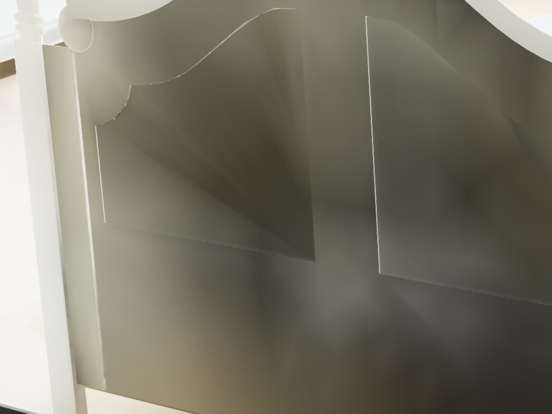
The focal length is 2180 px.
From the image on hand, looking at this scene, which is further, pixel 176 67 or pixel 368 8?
pixel 176 67

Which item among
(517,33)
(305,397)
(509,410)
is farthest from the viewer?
(305,397)

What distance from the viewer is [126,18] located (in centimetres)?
401.5

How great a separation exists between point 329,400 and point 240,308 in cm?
24.2

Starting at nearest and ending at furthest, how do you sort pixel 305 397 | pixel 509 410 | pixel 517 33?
pixel 517 33 → pixel 509 410 → pixel 305 397

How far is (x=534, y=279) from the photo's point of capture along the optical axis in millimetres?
3655

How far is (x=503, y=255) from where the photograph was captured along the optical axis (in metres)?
3.679

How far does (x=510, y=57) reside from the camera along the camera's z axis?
139.68 inches

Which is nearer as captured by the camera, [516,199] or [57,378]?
[516,199]

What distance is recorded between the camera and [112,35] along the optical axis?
4.052m

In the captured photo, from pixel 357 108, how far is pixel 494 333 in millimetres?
454

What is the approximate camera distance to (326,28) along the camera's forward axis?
375.2cm

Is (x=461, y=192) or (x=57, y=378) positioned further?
(x=57, y=378)

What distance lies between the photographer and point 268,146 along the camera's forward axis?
3.913 meters

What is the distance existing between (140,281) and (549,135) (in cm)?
99.7

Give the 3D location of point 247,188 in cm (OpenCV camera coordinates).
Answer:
(-5.2, -3.3, 397.2)

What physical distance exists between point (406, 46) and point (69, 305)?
1.029 metres

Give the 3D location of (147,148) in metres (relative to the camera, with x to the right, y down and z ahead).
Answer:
(-0.240, -0.110, 4.089)

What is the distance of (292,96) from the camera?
12.617ft

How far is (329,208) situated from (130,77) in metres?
0.478

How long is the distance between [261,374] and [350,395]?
20.1 cm

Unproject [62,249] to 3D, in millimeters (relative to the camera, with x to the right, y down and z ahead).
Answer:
(-421, 85, 4295)

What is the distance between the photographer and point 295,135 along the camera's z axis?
386.8 centimetres
